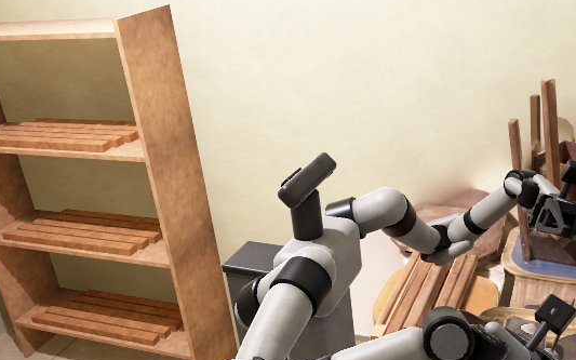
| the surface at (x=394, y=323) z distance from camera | 1.6 metres |
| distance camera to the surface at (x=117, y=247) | 2.6 metres |
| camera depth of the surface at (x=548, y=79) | 1.4 metres |
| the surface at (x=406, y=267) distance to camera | 1.9 metres |
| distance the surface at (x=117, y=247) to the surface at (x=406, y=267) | 1.3 metres |
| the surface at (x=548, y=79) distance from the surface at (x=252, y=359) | 1.0 metres |
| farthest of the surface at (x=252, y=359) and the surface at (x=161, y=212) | the surface at (x=161, y=212) |
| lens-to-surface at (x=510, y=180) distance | 1.3 metres |
